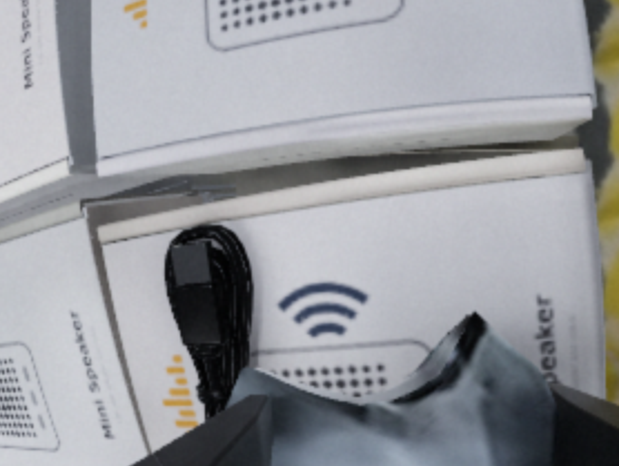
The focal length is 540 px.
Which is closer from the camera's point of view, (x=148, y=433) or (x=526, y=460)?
(x=526, y=460)

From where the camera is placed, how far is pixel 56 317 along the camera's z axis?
192 mm

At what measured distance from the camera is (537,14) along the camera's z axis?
12.8cm

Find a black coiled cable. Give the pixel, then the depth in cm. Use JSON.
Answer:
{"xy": [199, 275], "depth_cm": 15.3}

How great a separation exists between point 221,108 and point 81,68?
0.075m

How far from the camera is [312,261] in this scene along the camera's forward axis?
0.510 ft

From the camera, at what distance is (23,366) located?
0.665ft

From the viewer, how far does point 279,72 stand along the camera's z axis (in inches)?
6.02

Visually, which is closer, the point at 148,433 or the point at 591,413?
the point at 591,413

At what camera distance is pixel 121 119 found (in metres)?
0.172

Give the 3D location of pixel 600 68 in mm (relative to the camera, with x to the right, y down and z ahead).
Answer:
(166, -100, 271)

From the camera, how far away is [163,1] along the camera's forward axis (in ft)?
0.535

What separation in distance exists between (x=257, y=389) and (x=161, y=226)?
0.265 feet

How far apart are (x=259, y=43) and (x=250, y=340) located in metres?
0.091

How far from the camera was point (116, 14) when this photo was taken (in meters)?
0.170

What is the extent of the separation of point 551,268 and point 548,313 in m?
0.013

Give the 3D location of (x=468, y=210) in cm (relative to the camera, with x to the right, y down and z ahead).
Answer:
(4.3, -0.6, 14.0)
